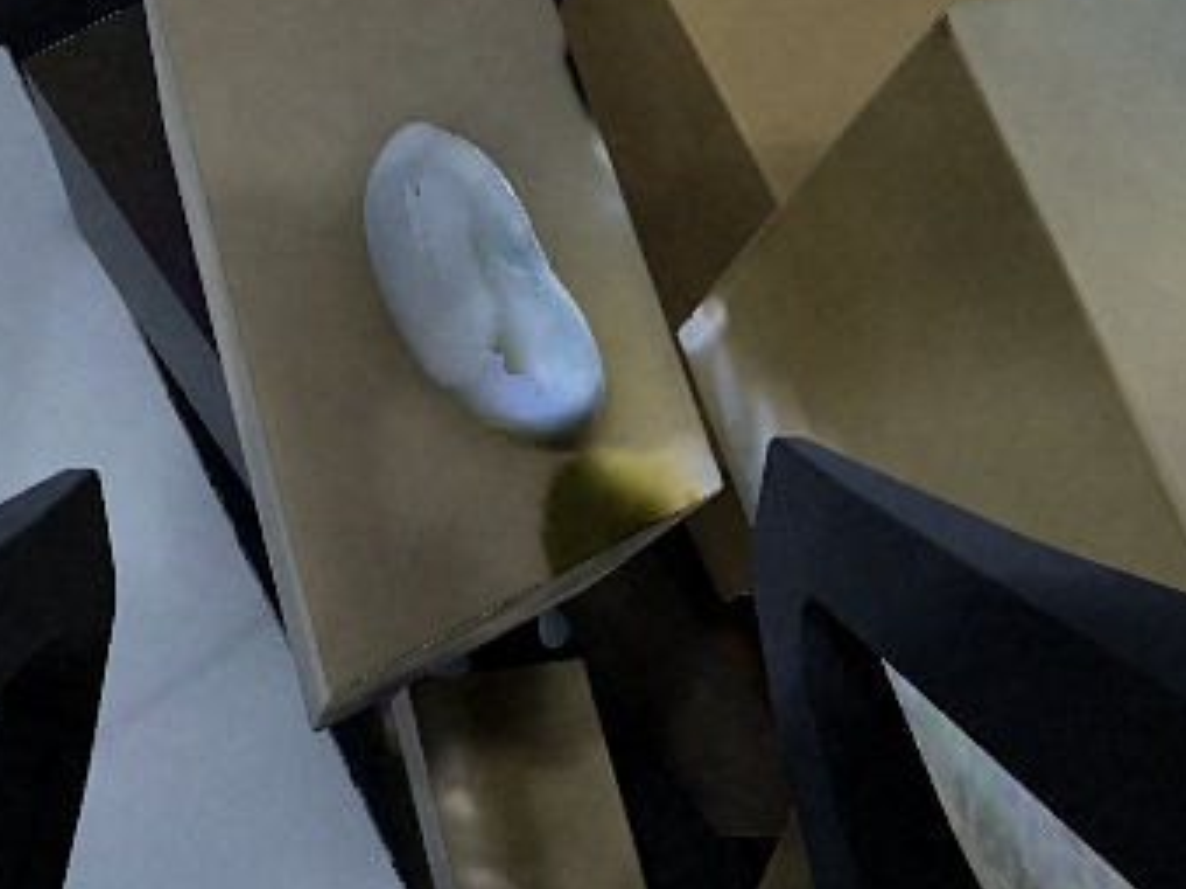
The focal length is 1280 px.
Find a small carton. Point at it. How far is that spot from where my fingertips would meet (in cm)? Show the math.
Where the fingertips would meet: pixel (432, 512), depth ≈ 11.2 cm
Small carton: pixel (530, 743), depth ≈ 35.2 cm
Ahead = object depth - fingertip depth = 35.2 - 11.2 = 24.0 cm
Right of the fingertips ≈ 2.9 cm
Down from the fingertips ≈ 8.6 cm
Distance = √(ahead² + right² + down²) = √(24.0² + 2.9² + 8.6²) = 25.7 cm
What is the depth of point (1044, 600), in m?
0.065
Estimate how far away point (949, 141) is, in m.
0.134
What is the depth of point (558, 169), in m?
0.233
